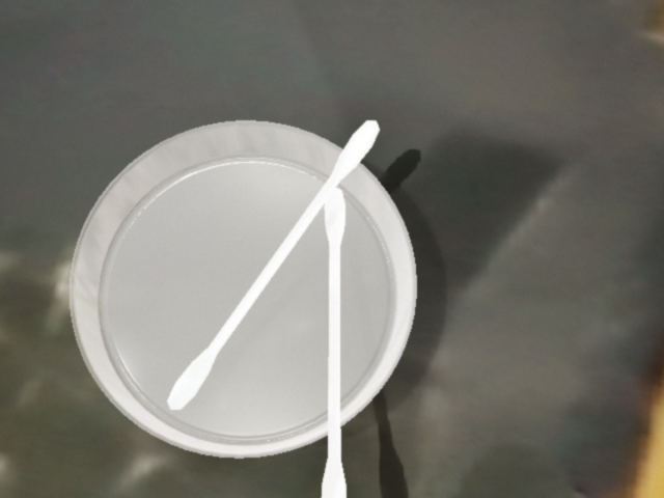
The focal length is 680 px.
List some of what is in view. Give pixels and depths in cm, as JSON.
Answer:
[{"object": "white cotton swab", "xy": [333, 210], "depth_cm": 15.5}]

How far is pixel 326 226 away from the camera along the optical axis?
0.15m

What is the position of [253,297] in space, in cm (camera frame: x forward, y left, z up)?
(14.5, 1.7, -1.0)

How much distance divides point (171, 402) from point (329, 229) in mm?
50

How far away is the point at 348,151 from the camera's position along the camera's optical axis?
0.15 metres

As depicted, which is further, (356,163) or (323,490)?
(356,163)

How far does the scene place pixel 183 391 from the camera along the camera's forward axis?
0.467ft

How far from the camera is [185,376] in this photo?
0.470 ft

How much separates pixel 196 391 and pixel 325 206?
5.0 cm

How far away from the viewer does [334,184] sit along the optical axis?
0.15 meters

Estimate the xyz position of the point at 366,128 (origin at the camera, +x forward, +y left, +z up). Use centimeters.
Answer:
(14.6, -0.7, 2.6)

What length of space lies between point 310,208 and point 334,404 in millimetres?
41

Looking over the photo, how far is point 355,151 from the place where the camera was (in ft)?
0.48

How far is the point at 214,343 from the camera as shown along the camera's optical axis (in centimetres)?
14.4

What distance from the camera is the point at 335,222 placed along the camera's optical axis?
0.504 feet

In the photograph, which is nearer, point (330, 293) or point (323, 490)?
point (323, 490)
